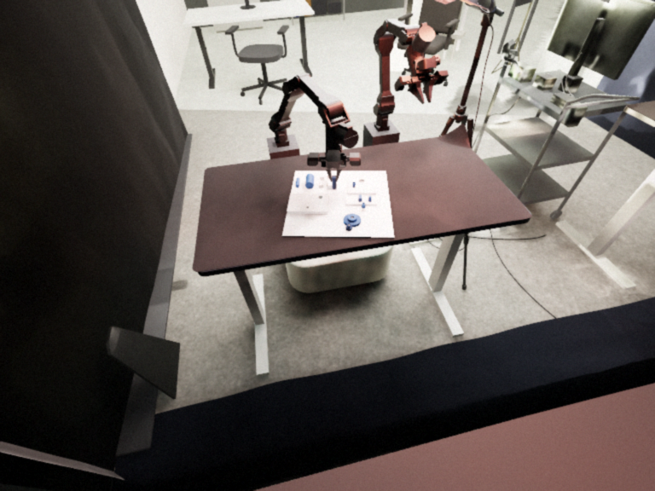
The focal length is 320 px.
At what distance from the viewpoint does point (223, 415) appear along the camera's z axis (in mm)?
1502

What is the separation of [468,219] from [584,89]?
4.818 ft

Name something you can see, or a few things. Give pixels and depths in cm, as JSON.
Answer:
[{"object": "dark grey tapered block", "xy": [147, 355], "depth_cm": 150.9}, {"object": "white task board", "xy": [310, 209], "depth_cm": 115.9}, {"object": "table", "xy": [621, 223], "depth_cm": 184.6}]

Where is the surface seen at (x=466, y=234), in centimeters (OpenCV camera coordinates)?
(75.8, -5.8, 173.1)

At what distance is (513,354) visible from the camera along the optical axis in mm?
1654

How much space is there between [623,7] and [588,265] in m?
1.392

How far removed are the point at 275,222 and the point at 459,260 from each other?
56.20 inches

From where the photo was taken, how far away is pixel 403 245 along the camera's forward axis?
2.193m

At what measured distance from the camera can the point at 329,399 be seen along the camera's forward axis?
153.3 centimetres

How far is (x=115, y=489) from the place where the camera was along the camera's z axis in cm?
132.8

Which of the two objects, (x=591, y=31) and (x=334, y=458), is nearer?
(x=334, y=458)

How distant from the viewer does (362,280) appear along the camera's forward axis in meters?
1.908

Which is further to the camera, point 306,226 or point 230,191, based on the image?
point 230,191

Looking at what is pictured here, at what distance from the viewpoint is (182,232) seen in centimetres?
235.9

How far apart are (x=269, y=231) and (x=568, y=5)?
6.915 feet

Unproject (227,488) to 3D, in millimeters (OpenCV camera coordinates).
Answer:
(-417, 1013, 1318)

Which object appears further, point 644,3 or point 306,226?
point 644,3

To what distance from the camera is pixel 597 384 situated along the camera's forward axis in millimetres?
1540
